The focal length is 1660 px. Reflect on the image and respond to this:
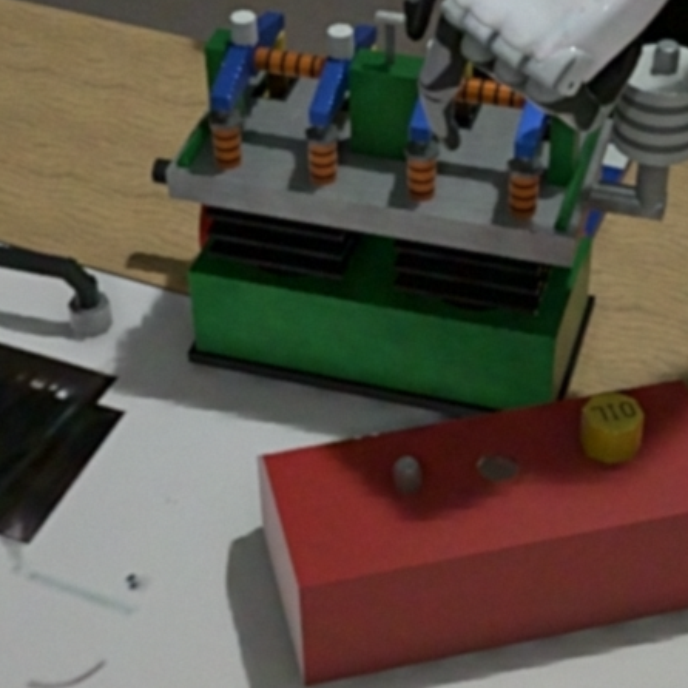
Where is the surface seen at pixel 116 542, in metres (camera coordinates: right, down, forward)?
(-0.116, 0.101, 0.845)

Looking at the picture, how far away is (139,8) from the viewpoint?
2727mm

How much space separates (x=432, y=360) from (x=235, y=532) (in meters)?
0.142

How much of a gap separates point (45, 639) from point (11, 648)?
0.054ft

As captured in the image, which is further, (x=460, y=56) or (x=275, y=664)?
(x=275, y=664)

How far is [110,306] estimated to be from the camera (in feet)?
3.157

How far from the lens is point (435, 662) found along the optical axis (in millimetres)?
784

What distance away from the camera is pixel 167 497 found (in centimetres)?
86.7

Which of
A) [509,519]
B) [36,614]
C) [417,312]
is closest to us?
[509,519]

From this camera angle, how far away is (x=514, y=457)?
783 millimetres

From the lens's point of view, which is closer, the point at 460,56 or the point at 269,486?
the point at 460,56

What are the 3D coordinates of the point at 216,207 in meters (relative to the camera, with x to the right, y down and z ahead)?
(-0.068, -0.073, 0.877)

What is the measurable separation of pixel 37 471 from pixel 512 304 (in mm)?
267

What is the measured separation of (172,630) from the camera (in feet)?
2.631

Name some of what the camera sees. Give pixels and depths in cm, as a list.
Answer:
- cover [384, 556]: 74.0 cm
- engine [363, 249]: 91.2 cm

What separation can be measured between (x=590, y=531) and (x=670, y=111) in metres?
0.200

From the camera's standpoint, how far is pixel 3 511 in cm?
86.2

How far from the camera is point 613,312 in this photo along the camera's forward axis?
38.11 inches
